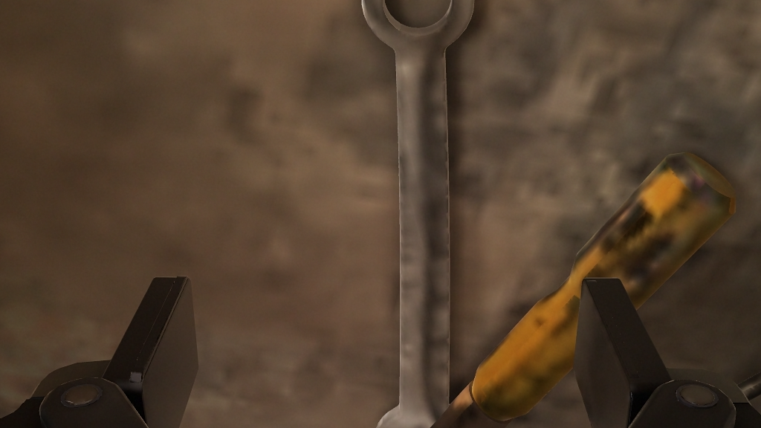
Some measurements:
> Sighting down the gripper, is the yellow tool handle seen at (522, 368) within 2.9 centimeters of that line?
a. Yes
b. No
b. No
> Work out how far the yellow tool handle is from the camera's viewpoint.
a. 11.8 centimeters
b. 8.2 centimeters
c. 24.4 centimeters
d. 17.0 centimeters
c. 24.4 centimeters
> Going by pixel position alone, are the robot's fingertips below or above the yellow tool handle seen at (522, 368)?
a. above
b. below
a. above
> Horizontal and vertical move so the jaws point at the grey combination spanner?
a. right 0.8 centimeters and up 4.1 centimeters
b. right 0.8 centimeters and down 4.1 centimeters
a. right 0.8 centimeters and up 4.1 centimeters
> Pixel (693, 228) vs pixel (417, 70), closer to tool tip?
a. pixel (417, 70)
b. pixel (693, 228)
a. pixel (417, 70)
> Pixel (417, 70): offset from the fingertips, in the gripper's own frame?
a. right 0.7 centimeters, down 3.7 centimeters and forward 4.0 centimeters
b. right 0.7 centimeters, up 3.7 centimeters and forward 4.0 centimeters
b. right 0.7 centimeters, up 3.7 centimeters and forward 4.0 centimeters
